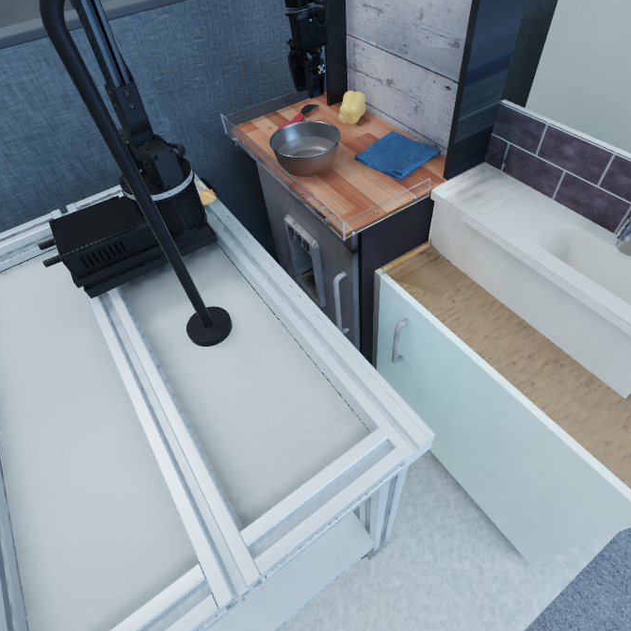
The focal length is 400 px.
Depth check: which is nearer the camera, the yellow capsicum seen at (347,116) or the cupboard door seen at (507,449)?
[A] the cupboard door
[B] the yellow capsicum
[A] the cupboard door
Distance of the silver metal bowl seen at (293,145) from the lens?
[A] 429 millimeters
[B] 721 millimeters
[B] 721 millimeters
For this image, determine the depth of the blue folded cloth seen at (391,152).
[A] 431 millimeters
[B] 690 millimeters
[B] 690 millimeters
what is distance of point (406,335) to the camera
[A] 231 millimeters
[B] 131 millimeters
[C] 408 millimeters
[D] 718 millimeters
[D] 718 millimeters
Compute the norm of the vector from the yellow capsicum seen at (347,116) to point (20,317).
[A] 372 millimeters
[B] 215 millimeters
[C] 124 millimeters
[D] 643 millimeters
[D] 643 millimeters
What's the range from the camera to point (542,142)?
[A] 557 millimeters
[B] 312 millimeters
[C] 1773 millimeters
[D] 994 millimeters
[A] 557 millimeters
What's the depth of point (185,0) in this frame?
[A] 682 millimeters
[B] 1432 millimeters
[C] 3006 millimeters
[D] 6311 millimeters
[A] 682 millimeters
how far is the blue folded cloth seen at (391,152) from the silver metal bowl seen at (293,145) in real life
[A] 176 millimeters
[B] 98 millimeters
[A] 176 millimeters
